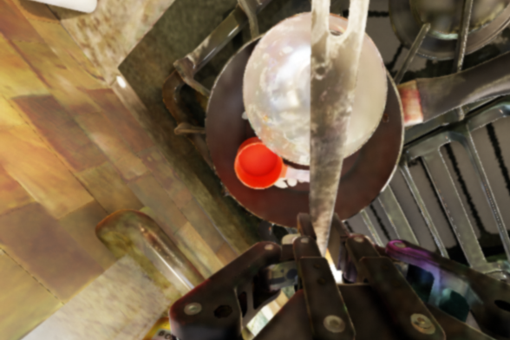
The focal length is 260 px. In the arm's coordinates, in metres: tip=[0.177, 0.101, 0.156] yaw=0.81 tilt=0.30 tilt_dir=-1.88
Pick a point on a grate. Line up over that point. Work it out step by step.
Grate: at (454, 212)
Where the gripper would land: (329, 163)
Offset right in the picture ≈ 0.159 m
Offset up in the picture ≈ -0.058 m
Picture right, in the arm's axes = (cos(yaw), sin(yaw)) = (cos(0.81), sin(0.81)) = (0.689, 0.724)
Picture up, in the arm's axes = (-sin(yaw), cos(yaw)) = (-0.724, 0.689)
Move = offset right × picture right + offset up × picture up = 0.159 × (0.689, 0.724) + (-0.058) × (-0.724, 0.689) = (0.152, 0.075) m
Goal = tip + move = (0.177, 0.101) + (0.152, 0.075) = (0.329, 0.176) m
Length of the move = √(0.152² + 0.075²) = 0.169 m
Already lined up (within 0.02 m)? 0.169 ≥ 0.02, so no
